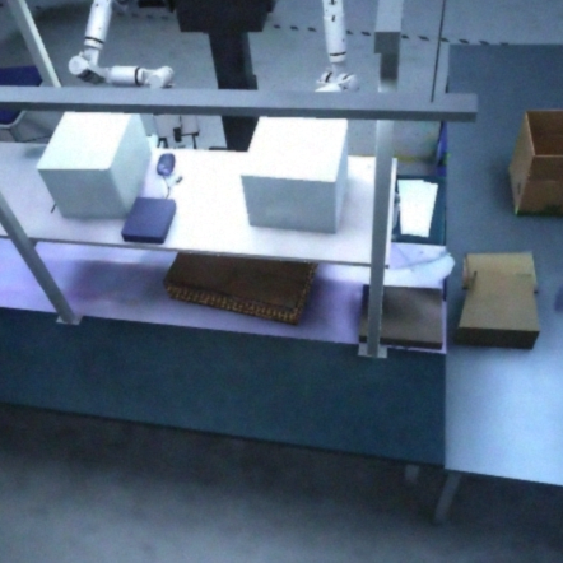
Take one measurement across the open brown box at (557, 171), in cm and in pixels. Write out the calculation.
Real span ≈ 37.0 cm
Endpoints: (557, 216), (559, 109)
Apparent span = √((559 - 557)² + (216 - 109)²) = 107 px
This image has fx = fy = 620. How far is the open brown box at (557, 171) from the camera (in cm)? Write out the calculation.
Depth = focal length × real span / apparent span = 620 × 37.0 / 107 = 214.4 cm
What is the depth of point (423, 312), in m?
1.944
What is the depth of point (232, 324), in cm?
205.6
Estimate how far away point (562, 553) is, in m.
2.058
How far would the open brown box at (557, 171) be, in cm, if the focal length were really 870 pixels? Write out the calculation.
Depth = focal length × real span / apparent span = 870 × 37.0 / 107 = 300.8 cm
